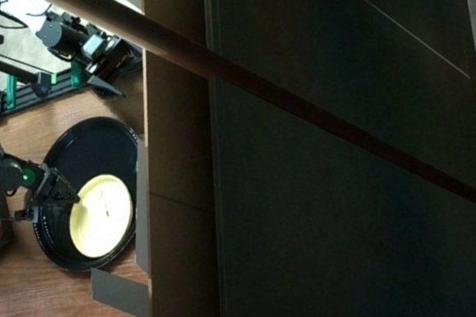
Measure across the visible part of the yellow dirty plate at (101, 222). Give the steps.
Real size: about 18.2 cm
Opposite edges: (101, 175), (101, 255)
Size in the image = 255 - 175 = 80 px
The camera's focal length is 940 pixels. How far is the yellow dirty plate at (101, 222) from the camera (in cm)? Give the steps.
Depth = focal length * real size / size in the image = 940 * 18.2 / 80 = 213.8 cm
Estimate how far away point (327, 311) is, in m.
1.53
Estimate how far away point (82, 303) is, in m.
2.12
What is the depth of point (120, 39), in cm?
196.1
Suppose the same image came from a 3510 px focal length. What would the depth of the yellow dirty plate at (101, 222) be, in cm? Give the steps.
Depth = focal length * real size / size in the image = 3510 * 18.2 / 80 = 798.5 cm
